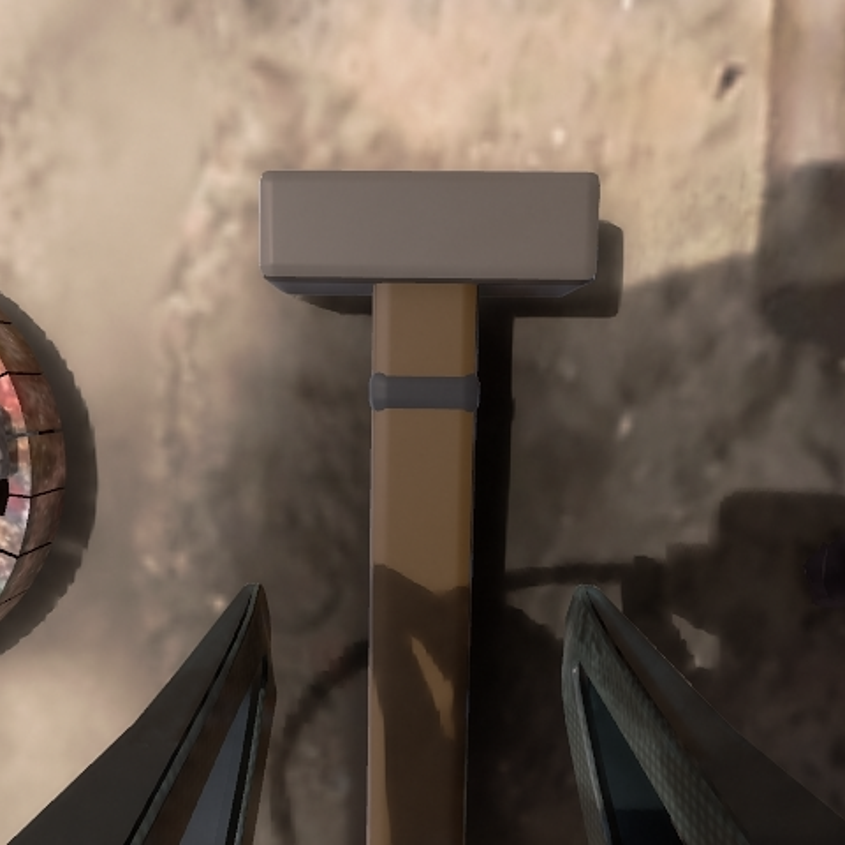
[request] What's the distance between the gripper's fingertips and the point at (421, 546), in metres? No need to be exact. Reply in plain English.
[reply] About 0.03 m straight-line.
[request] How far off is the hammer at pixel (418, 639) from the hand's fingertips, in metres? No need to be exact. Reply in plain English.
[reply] My estimate: 0.04 m.
